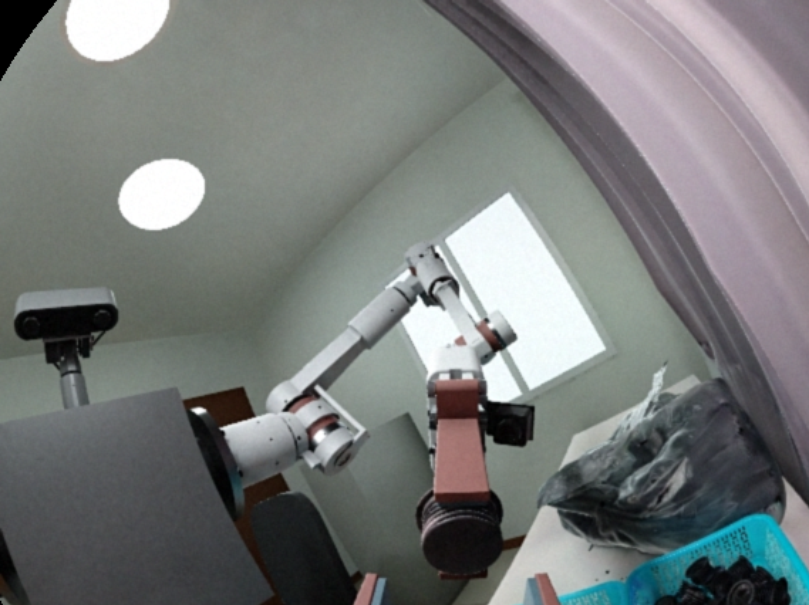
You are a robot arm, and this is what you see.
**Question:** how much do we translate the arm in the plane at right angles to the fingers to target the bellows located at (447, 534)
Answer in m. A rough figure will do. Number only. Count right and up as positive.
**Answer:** +0.00, +0.02

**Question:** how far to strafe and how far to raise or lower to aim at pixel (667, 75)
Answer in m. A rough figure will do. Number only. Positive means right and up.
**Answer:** +0.16, +0.28

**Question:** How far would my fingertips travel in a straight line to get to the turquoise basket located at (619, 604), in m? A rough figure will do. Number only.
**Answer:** 0.42

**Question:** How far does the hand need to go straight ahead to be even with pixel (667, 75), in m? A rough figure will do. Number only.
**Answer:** 0.12

